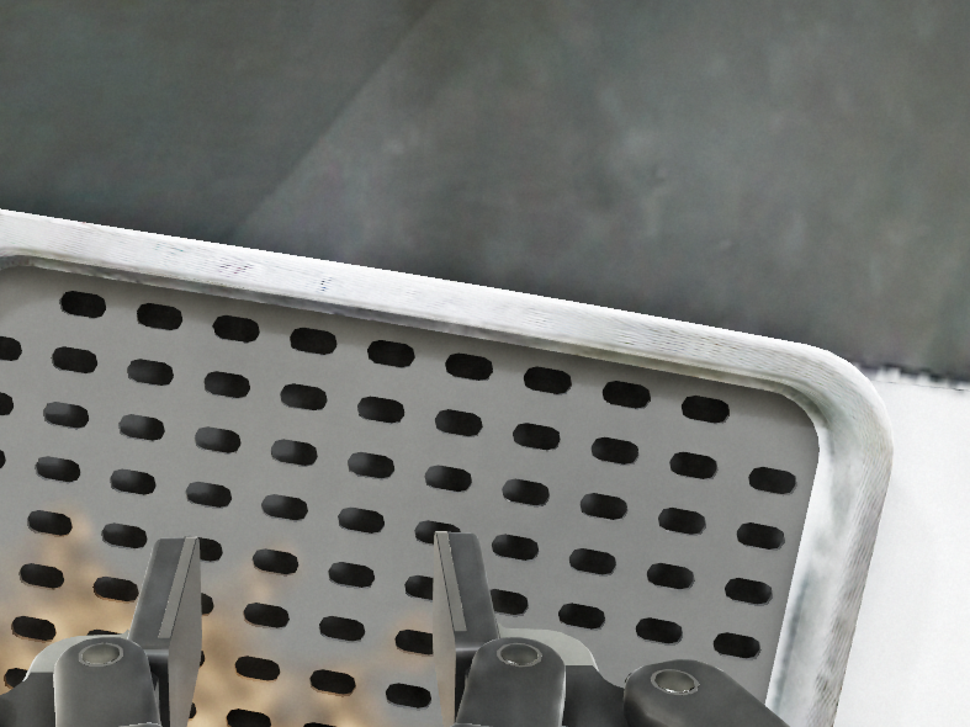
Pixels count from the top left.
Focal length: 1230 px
<question>Before approaching point column 632, row 392, how far must I move horizontally and vertically to be lined up? No need to be exact.</question>
<answer>Right by 7 cm, up by 0 cm</answer>
<question>How far is point column 632, row 392 in front of your fingers, counting only the direction they point? No need to be exact.</question>
<answer>Roughly 9 cm</answer>
<question>gripper has to go left to reach point column 259, row 610? (yes/no)</question>
<answer>Yes</answer>
